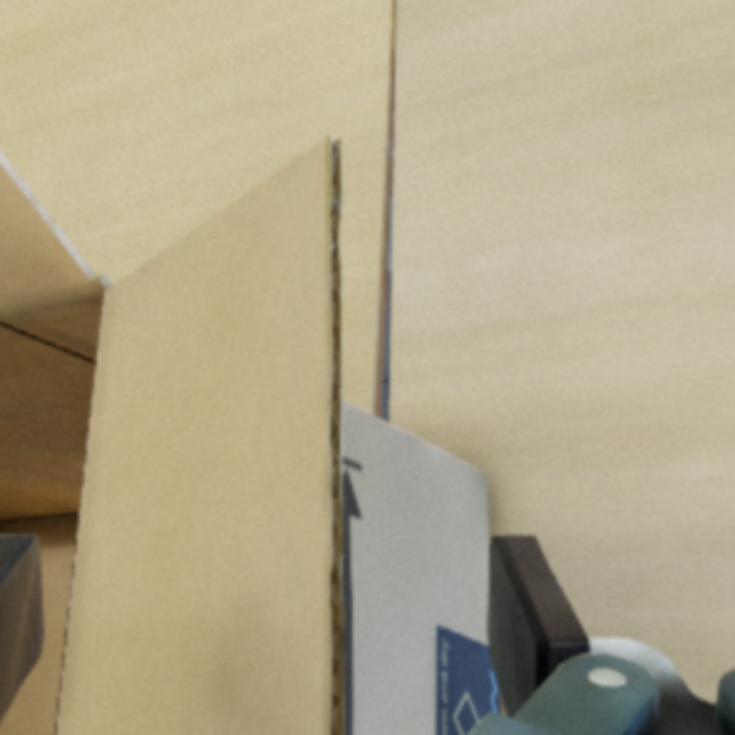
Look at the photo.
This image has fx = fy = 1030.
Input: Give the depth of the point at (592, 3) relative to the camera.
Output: 55.3 centimetres
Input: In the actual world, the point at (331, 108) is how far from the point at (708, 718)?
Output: 53.7 centimetres
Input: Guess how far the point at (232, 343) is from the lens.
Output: 21.9 centimetres
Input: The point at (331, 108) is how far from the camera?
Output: 62.6 centimetres
